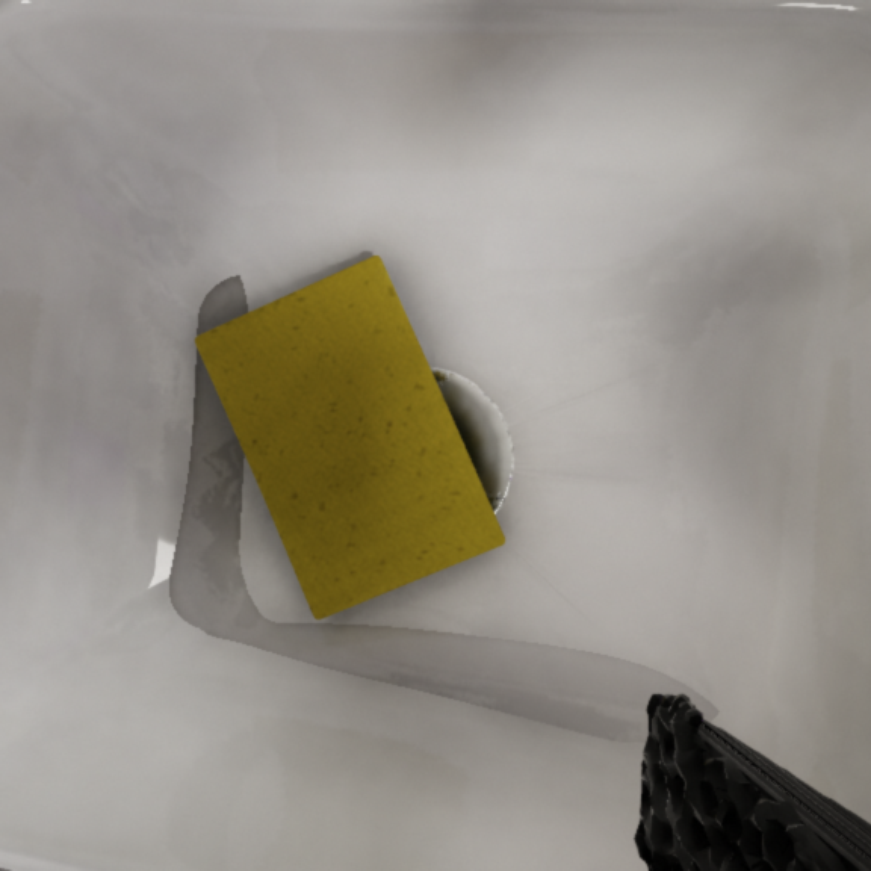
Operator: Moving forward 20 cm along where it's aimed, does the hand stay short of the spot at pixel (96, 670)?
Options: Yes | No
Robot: No
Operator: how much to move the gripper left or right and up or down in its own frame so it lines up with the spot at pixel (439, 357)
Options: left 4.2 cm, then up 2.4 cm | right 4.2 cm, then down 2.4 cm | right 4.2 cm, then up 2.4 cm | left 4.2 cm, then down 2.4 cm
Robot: right 4.2 cm, then down 2.4 cm
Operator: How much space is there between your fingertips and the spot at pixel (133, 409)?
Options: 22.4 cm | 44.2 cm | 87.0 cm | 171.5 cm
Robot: 22.4 cm
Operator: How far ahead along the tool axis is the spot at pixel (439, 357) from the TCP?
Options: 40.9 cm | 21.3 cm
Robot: 21.3 cm
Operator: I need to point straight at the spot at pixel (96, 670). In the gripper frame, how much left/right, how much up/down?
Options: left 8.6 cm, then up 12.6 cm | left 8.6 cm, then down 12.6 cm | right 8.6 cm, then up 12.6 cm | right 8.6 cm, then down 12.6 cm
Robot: left 8.6 cm, then down 12.6 cm
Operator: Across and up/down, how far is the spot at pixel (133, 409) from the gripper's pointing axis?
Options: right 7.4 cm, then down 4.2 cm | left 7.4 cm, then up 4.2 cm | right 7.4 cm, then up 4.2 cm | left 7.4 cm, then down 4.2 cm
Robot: left 7.4 cm, then down 4.2 cm
